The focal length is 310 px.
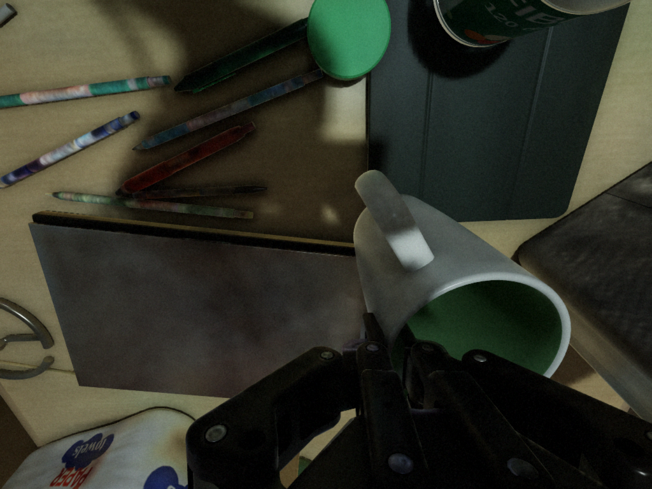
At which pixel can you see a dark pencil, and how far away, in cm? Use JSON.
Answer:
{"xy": [163, 195], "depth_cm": 30.1}

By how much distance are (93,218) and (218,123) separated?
0.16 m

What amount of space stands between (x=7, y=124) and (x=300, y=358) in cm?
35.9

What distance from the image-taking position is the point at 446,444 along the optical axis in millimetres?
79

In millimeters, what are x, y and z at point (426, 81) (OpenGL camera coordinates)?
(82, 133, -253)

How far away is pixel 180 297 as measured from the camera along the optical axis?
1.096 feet

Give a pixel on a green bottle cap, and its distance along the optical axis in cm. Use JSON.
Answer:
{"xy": [358, 40], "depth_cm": 22.3}

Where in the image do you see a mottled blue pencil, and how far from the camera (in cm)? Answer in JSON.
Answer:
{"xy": [291, 83], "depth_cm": 25.8}

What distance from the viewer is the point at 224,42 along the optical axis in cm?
25.3

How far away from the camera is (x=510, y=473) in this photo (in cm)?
6.4

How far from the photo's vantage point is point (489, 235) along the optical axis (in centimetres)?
32.6

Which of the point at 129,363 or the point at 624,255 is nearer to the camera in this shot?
the point at 624,255

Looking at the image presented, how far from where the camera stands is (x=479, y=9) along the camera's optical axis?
176 mm

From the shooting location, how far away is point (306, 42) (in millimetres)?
252

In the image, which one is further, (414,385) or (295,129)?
(295,129)

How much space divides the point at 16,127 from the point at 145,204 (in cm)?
12.6

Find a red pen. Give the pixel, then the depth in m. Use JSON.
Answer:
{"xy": [190, 157], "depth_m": 0.281}

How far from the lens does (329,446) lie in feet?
0.26

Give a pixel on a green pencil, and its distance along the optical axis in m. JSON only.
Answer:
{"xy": [116, 200], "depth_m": 0.303}

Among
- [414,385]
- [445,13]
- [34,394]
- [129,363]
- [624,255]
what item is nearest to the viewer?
[414,385]

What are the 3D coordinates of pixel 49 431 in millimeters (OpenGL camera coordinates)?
(-420, -283, -470)

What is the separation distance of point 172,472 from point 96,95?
1.414 feet

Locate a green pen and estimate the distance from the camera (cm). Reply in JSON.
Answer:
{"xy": [291, 29], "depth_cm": 23.9}
